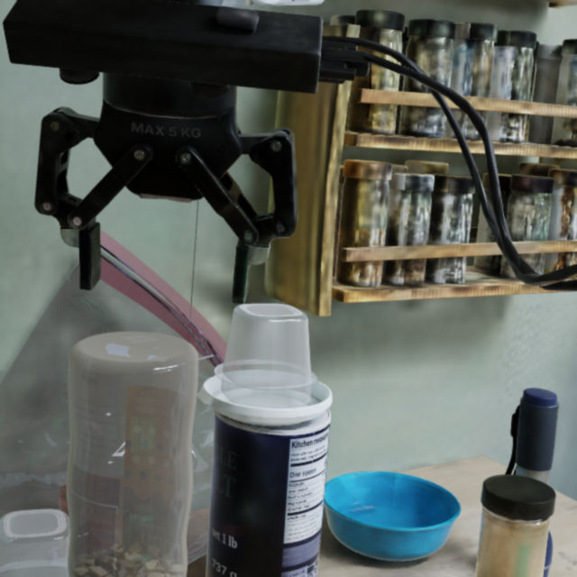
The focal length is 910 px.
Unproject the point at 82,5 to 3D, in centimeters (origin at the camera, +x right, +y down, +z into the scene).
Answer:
(-9.4, -12.9, 41.4)

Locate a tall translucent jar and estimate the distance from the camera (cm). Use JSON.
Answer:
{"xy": [112, 462], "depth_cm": 54.2}

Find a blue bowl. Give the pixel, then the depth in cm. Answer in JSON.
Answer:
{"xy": [374, 503], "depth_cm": 81.4}

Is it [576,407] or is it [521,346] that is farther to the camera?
[576,407]

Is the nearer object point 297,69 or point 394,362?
point 297,69

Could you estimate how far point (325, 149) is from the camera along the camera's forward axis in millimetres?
720

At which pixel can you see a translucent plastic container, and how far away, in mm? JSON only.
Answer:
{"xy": [279, 330], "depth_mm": 626}

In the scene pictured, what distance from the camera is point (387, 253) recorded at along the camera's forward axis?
0.763 m

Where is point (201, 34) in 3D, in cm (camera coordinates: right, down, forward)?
(-3.8, -11.2, 40.1)

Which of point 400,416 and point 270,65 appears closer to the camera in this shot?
point 270,65

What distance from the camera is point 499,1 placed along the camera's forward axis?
0.908 metres

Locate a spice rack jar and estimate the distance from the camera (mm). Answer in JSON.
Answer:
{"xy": [362, 199], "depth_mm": 751}

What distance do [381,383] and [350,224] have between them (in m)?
0.225

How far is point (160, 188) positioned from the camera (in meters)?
0.516

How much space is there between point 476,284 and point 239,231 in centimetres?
37.0

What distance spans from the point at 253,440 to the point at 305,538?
85 mm

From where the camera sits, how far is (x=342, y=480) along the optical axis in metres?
0.801

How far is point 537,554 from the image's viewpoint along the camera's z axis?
0.623 metres

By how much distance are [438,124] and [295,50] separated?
39.7 cm

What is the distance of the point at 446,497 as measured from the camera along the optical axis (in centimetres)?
78.2

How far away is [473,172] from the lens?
0.451m
